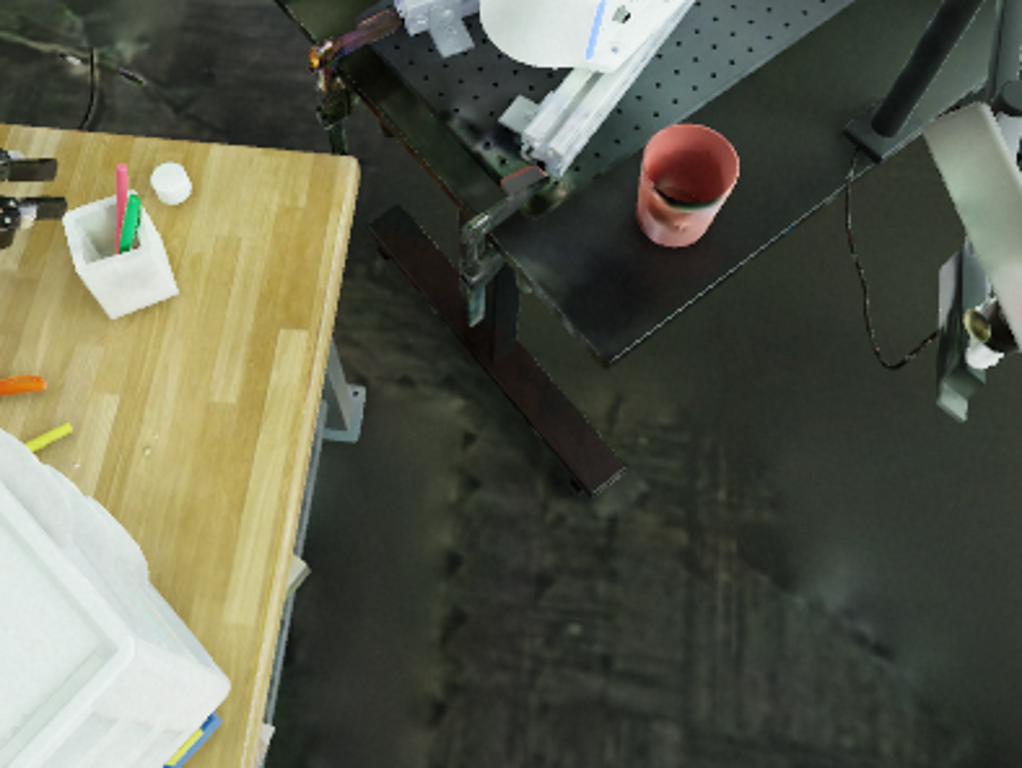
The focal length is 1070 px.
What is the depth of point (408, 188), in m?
1.93
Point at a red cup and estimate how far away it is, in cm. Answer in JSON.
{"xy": [688, 188], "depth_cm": 102.4}
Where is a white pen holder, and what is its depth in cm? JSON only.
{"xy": [123, 284], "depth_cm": 96.7}
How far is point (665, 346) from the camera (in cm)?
177.0
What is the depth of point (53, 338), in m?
1.01
